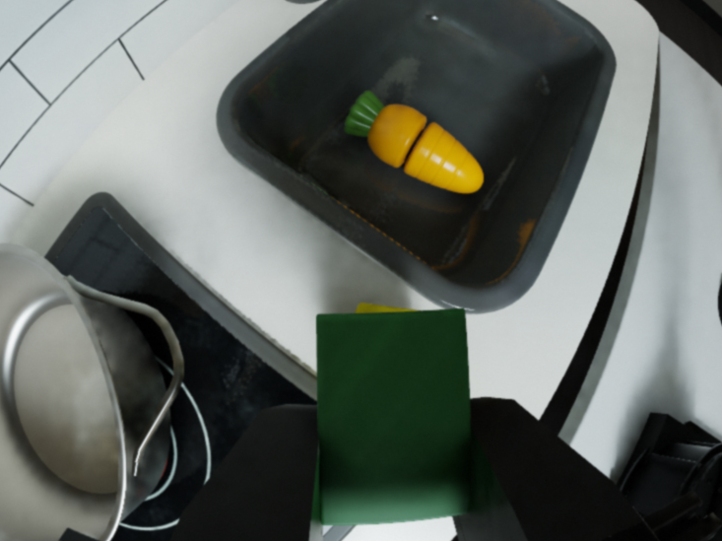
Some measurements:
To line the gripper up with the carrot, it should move 2 cm right and 8 cm up.
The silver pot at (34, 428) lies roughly 18 cm from the fingertips.
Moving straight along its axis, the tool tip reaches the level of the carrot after 15 cm.
